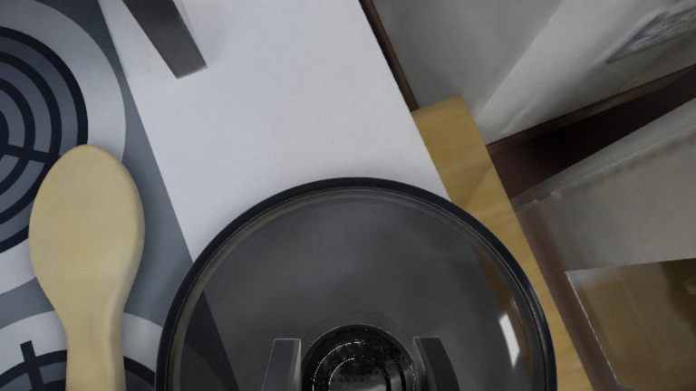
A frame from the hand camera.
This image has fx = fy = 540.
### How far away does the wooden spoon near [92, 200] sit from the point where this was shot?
18.4 cm

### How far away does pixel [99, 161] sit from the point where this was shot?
18.8 cm

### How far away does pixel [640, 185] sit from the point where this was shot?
60.9 cm

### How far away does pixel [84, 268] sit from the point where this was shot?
17.6 cm

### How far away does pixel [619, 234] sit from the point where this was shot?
68.9 cm

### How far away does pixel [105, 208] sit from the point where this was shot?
18.2 cm

